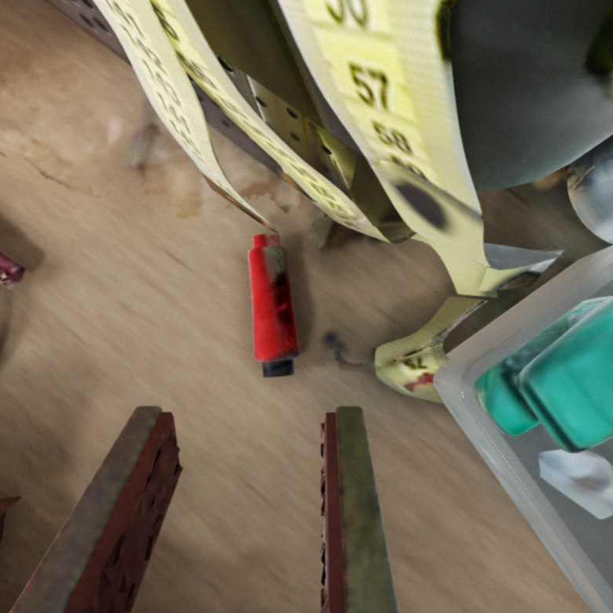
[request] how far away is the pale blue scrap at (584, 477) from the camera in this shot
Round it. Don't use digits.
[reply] seventeen centimetres
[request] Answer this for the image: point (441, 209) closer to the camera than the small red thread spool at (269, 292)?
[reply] yes
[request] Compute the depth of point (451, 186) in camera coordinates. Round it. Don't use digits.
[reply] six centimetres
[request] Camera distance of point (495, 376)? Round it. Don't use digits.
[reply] sixteen centimetres
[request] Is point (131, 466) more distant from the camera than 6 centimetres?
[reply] yes
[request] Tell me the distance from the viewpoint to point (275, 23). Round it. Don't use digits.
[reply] six centimetres
